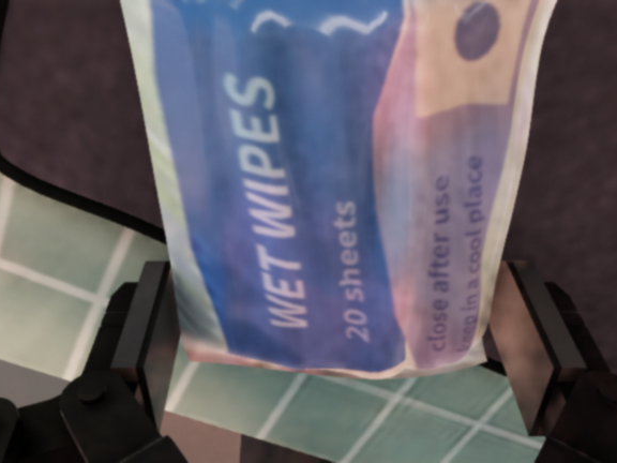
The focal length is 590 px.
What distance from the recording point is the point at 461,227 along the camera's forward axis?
11.6 centimetres

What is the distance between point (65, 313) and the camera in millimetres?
204

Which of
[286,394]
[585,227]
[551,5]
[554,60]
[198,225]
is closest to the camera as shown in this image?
[551,5]

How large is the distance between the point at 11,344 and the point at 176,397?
6.3 centimetres

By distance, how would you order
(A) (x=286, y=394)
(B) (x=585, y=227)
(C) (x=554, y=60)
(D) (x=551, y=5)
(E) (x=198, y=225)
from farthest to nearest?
(A) (x=286, y=394)
(B) (x=585, y=227)
(C) (x=554, y=60)
(E) (x=198, y=225)
(D) (x=551, y=5)

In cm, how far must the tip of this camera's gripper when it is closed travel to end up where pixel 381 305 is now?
3.3

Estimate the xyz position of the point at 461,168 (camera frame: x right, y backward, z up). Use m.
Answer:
(0.028, -0.110, 0.012)

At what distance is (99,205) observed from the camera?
0.578 feet

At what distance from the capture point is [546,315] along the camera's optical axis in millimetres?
130

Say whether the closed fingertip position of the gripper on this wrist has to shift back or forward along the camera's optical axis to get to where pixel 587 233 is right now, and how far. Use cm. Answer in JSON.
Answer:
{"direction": "forward", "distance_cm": 3.3}

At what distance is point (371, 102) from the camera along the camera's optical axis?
3.89 inches

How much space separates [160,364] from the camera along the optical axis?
0.429ft

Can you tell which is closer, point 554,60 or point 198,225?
point 198,225

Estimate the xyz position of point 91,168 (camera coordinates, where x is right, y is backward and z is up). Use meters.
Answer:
(-0.063, -0.170, 0.018)

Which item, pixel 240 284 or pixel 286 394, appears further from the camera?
pixel 286 394

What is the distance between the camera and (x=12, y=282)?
196 millimetres

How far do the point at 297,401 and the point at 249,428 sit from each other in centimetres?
2.4

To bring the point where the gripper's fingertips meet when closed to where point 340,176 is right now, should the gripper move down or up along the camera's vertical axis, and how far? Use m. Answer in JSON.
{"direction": "up", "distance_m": 0.022}

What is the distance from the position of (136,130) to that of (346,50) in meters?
0.089

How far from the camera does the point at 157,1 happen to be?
10.0 cm

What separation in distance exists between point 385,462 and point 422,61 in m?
0.202

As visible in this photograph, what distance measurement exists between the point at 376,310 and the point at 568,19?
9.4 cm

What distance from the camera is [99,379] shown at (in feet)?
0.363

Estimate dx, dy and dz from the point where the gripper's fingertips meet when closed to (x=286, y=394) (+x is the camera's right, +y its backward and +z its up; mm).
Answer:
(-16, -72, -51)

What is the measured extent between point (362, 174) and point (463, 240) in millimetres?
26

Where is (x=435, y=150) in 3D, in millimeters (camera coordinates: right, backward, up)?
(22, -105, 14)
